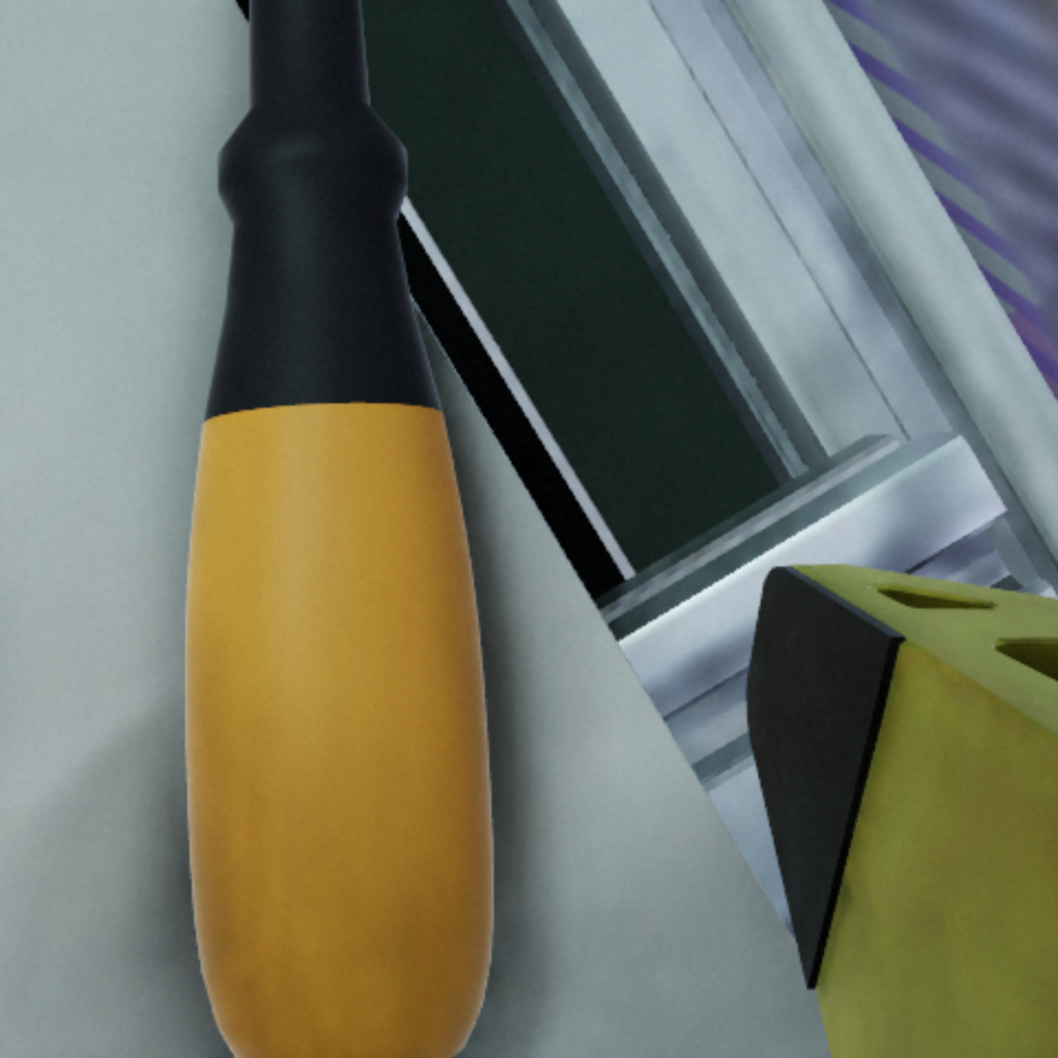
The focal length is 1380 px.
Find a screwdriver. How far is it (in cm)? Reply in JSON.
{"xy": [314, 891], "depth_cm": 10.4}
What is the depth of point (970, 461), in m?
0.150
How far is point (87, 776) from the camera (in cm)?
13.2
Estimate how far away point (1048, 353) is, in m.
0.197
